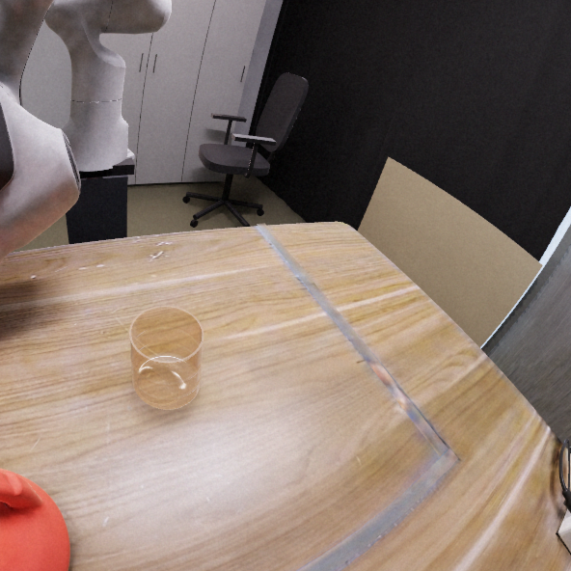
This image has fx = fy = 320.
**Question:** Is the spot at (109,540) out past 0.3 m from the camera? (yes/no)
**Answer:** no

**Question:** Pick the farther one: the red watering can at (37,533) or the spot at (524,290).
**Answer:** The spot at (524,290), I'd say.

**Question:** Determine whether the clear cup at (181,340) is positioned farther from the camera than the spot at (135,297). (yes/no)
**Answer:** no

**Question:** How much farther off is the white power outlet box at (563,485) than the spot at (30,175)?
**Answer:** By about 0.045 m.

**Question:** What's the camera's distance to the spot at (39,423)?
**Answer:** The spot at (39,423) sits about 0.201 m away.

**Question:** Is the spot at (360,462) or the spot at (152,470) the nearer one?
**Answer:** The spot at (152,470) is closer.

